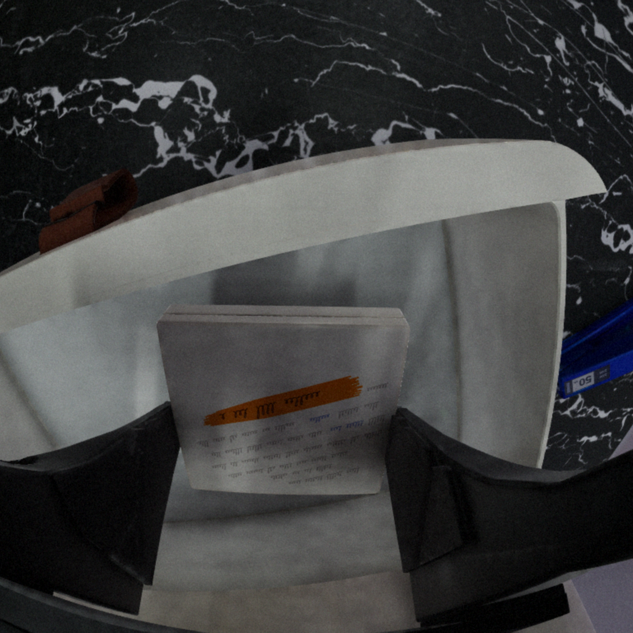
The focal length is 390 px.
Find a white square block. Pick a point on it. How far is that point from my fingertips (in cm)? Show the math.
Where the fingertips would meet: at (283, 402), depth ≈ 13.6 cm
White square block: at (235, 424), depth ≈ 12.8 cm
Ahead = object depth − fingertip depth = 12.8 − 13.6 = -0.8 cm
Right of the fingertips ≈ -1.6 cm
Down from the fingertips ≈ 0.7 cm
Total distance = √(ahead² + right² + down²) = √((-0.8)² + (-1.6)² + 0.7²) = 1.9 cm
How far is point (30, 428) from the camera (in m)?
0.168
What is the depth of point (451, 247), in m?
0.143
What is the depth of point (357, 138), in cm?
20.4
